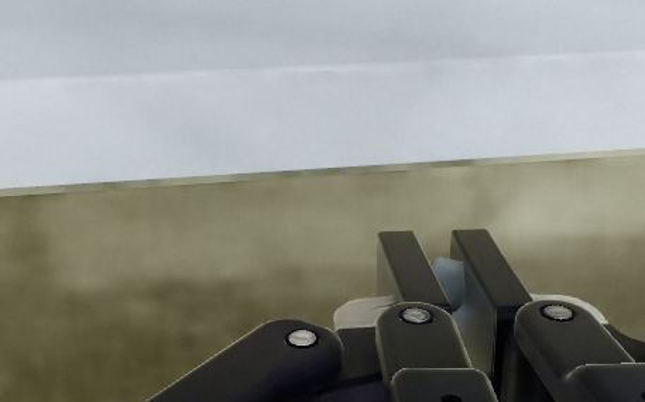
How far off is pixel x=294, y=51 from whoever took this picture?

I'd say 10.7 centimetres.

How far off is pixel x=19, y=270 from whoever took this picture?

It's 29.6 centimetres away.

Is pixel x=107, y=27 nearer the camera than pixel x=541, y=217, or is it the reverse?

I'd say pixel x=107, y=27.

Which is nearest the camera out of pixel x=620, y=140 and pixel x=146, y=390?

Pixel x=620, y=140 is closer to the camera.

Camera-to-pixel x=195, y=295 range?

32.6 centimetres from the camera.

